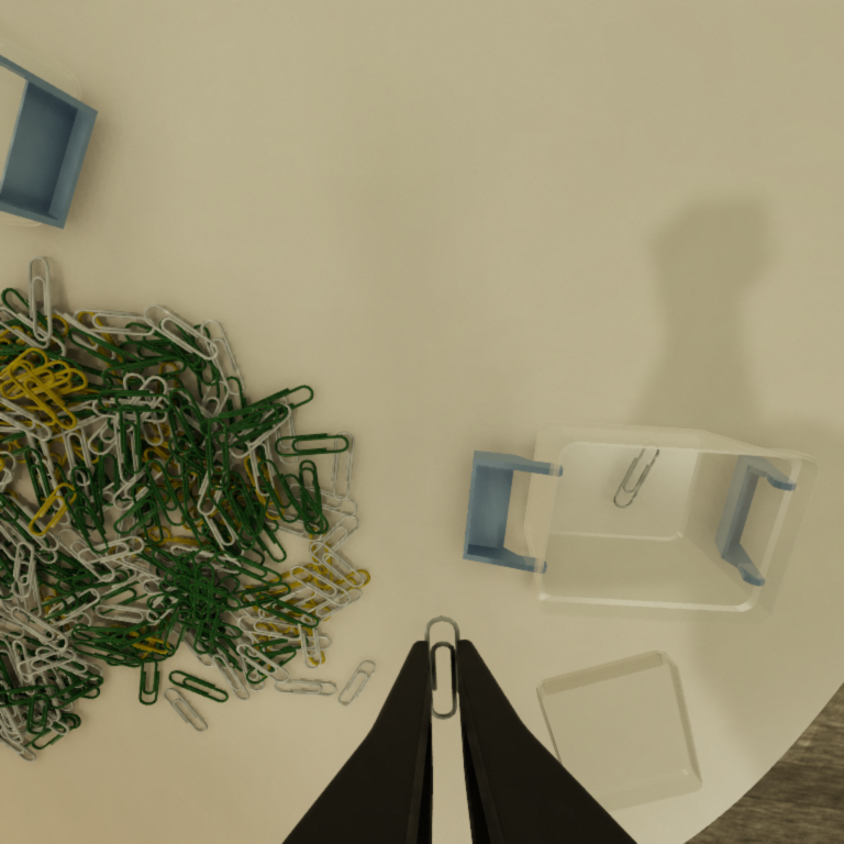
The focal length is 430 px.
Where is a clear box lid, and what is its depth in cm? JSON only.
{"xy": [629, 758], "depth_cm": 21.2}
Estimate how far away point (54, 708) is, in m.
0.198
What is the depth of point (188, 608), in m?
0.186
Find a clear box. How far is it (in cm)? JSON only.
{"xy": [663, 548], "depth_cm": 17.4}
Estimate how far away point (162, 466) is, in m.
0.165
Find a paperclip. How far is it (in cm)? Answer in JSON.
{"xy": [450, 645], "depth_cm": 9.8}
